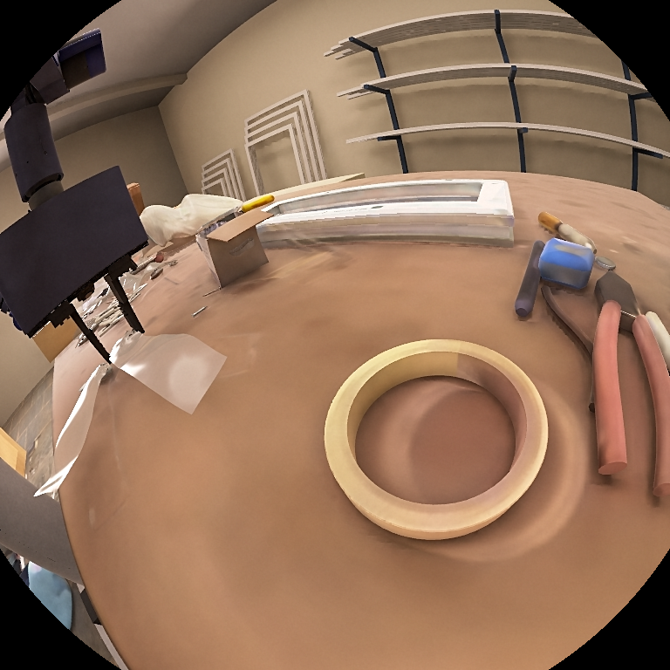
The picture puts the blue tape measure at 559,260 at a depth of 6.4 inches.
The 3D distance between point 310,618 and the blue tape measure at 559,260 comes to 10.8 inches.
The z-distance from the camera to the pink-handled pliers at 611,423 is 2.8 inches.
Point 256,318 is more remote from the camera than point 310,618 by 7.4 inches.
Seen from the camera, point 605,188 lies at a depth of 17.4 inches.
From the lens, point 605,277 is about 5.5 inches away.
